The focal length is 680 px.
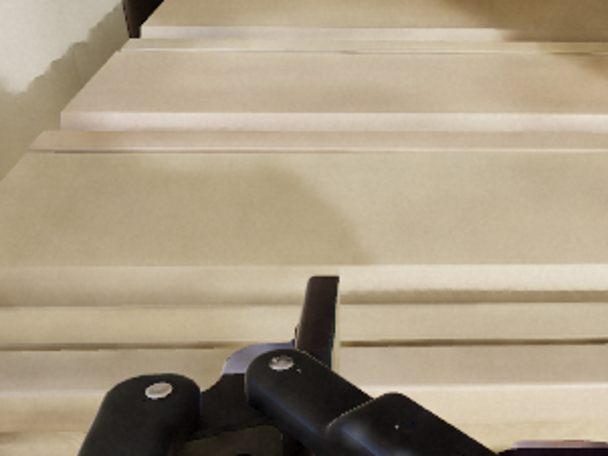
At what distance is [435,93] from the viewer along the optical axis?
1.313ft

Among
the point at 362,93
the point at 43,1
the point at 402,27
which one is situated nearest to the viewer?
the point at 362,93

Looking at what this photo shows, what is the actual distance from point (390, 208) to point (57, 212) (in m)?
0.145

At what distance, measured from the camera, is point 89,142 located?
37.0cm

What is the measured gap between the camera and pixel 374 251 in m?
0.276

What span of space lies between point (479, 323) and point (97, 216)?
172 mm

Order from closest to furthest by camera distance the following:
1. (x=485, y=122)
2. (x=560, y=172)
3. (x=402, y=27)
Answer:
(x=560, y=172) → (x=485, y=122) → (x=402, y=27)

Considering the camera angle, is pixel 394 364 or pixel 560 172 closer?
pixel 394 364

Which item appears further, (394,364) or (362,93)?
(362,93)

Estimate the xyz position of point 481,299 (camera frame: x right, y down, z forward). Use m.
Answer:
(0.071, 0.029, 0.262)

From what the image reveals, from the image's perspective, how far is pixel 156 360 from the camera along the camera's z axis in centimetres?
23.1

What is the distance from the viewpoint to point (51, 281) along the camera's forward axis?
28.2cm

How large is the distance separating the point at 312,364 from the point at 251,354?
0.019 meters

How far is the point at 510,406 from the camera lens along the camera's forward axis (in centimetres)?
21.2

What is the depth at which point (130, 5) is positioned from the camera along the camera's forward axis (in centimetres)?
75.5

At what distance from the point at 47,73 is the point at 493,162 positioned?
1.324 ft

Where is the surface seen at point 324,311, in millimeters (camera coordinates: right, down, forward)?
(4, 17, 135)

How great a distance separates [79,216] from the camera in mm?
312

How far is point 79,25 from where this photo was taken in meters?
0.643

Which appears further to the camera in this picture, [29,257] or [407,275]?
[29,257]

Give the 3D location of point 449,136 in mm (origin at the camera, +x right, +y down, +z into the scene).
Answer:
(78, -49, 354)

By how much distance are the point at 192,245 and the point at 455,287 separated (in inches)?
4.28

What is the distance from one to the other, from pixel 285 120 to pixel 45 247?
0.488 ft
